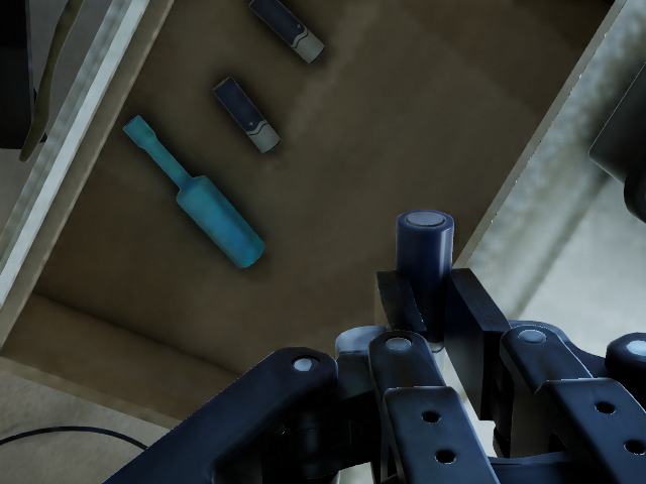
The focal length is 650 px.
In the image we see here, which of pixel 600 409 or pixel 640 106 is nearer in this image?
pixel 600 409

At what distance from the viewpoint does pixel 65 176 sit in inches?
12.09

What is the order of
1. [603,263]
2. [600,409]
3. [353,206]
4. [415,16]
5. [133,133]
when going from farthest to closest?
[353,206] > [415,16] > [133,133] > [603,263] > [600,409]

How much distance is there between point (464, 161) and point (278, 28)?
0.15m

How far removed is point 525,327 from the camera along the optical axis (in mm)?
129

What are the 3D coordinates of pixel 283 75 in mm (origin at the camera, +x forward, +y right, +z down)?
(397, -24, -102)

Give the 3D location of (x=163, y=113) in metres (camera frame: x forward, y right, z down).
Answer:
(0.388, -0.095, -0.077)

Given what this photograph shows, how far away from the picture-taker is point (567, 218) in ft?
0.88

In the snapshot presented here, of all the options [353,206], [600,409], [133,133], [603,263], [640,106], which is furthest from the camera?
[353,206]

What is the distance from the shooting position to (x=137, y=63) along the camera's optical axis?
299 mm

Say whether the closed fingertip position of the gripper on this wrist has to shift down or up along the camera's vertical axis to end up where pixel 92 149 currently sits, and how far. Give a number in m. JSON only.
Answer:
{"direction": "up", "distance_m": 0.060}

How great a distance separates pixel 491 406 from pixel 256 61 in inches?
11.86

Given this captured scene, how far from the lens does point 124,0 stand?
0.28 m

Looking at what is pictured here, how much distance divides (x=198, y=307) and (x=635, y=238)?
268 millimetres

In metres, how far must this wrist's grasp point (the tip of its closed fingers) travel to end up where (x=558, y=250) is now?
0.12

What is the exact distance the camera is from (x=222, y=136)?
40.0cm

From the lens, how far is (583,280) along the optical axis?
27.5 cm

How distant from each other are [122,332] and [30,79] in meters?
0.54

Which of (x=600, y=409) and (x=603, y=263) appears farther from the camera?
(x=603, y=263)

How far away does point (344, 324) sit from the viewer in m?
0.46

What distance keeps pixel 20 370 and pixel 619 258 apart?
28.9cm

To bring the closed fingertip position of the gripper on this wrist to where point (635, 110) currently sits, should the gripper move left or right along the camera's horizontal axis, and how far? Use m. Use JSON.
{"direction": "right", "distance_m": 0.088}

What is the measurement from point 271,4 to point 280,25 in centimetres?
1.2

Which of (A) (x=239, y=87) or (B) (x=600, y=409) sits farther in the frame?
(A) (x=239, y=87)

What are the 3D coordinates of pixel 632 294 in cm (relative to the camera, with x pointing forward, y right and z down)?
(28.3, 13.4, 2.3)

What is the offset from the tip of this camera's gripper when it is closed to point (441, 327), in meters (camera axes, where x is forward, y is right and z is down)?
(-0.004, 0.005, 0.005)

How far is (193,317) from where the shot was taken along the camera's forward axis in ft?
1.41
